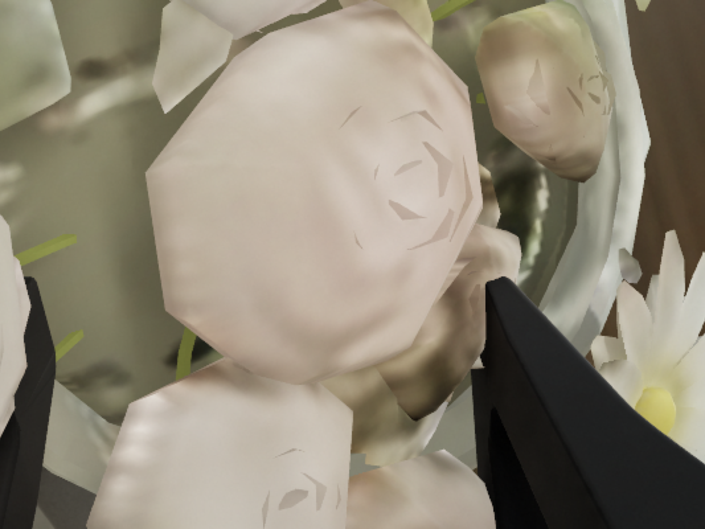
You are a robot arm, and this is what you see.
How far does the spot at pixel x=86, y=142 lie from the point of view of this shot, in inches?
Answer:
4.6
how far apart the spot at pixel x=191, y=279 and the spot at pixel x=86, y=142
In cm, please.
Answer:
4.2
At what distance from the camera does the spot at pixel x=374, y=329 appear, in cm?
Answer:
8.9
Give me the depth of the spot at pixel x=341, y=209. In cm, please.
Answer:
8.3
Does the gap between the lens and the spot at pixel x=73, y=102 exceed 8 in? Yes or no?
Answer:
no
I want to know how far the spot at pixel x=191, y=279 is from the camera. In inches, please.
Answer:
3.2
